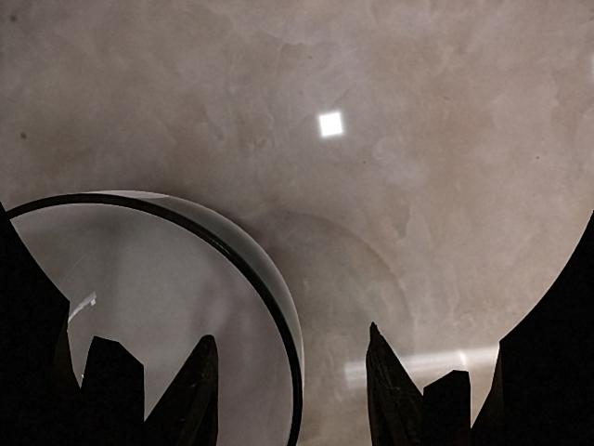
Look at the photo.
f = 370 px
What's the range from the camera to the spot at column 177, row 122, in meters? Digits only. 0.157
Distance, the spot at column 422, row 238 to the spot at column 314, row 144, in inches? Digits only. 2.4
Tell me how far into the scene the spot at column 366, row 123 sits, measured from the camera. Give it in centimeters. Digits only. 15.3
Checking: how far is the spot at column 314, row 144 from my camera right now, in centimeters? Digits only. 15.6
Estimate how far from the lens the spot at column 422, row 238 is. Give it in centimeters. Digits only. 15.8
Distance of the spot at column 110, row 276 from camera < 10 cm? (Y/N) N
